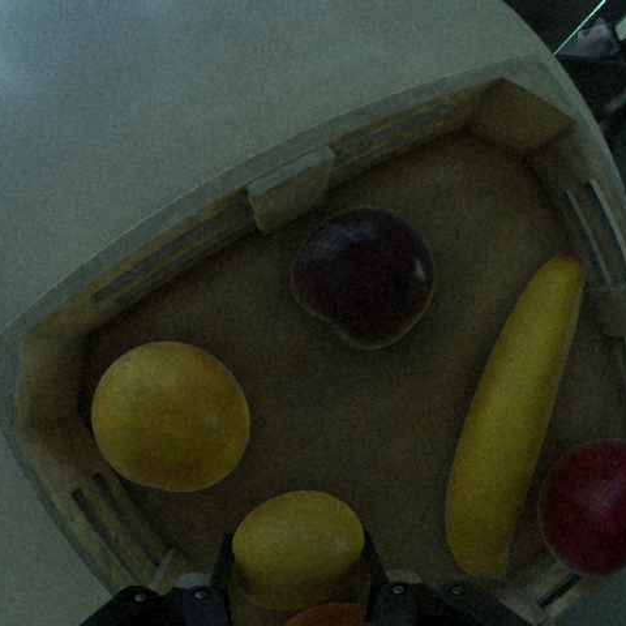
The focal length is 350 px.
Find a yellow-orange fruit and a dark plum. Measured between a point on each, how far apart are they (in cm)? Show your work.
Yellow-orange fruit: pixel (172, 398), depth ≈ 10.0 cm
Dark plum: pixel (359, 292), depth ≈ 10.6 cm
Gap across the image ≈ 6.5 cm
Depth gap = 10.6 − 10.0 = 0.6 cm
Total distance = √(gap across the image² + depth gap²) = √(6.5² + 0.6²) = 6.5 cm
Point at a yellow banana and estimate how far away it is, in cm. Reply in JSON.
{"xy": [535, 371], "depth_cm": 11.5}
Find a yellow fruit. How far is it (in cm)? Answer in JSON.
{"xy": [274, 549], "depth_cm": 9.8}
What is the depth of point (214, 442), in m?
0.104
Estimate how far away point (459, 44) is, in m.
0.164
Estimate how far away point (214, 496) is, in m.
0.152
